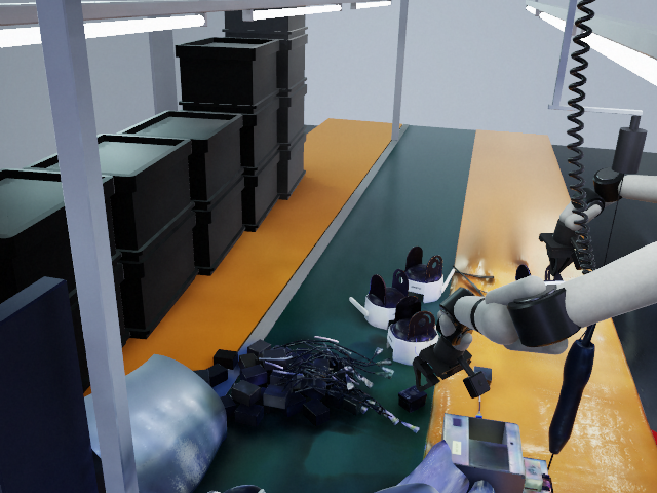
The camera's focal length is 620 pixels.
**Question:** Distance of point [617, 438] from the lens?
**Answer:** 1.30 meters

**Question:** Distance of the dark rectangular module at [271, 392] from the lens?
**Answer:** 1.31 meters

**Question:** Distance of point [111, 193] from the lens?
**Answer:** 1.41 meters

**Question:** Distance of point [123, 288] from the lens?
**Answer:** 1.55 meters

